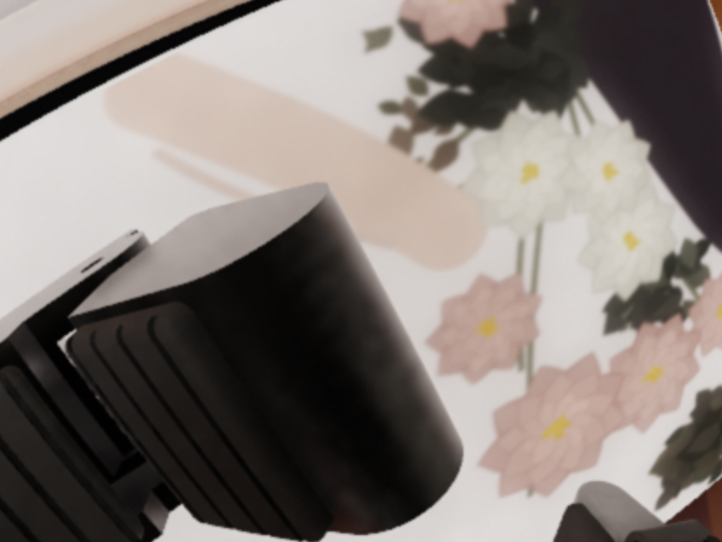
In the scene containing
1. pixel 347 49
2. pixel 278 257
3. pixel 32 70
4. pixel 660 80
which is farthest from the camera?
pixel 660 80

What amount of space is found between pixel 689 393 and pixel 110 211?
18.5 cm

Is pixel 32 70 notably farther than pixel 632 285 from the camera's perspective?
No

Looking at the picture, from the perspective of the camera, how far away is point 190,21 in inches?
5.63

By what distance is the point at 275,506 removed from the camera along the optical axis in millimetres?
41

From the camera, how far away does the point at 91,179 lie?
13.0cm

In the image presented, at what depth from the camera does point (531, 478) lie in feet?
0.566

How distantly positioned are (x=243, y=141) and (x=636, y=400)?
140 mm

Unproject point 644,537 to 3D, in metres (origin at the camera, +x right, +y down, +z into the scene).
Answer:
(0.056, 0.050, 0.102)

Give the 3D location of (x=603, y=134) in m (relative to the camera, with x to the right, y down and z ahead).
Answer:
(0.069, -0.038, 0.163)

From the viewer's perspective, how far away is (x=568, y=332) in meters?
0.168

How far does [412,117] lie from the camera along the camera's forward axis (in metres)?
0.148

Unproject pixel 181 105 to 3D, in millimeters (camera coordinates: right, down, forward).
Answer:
(-41, -38, 133)

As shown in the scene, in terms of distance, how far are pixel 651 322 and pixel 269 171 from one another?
0.404ft

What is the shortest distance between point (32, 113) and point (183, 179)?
0.044 m

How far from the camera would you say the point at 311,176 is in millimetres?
144

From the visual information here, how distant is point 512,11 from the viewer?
151 mm

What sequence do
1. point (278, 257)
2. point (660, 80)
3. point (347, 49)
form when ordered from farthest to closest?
point (660, 80)
point (347, 49)
point (278, 257)

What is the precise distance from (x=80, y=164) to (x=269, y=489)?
0.374ft

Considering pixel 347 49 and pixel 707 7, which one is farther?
pixel 707 7

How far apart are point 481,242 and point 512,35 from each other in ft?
0.182

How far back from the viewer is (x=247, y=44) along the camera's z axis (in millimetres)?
135

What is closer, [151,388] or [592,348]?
[151,388]
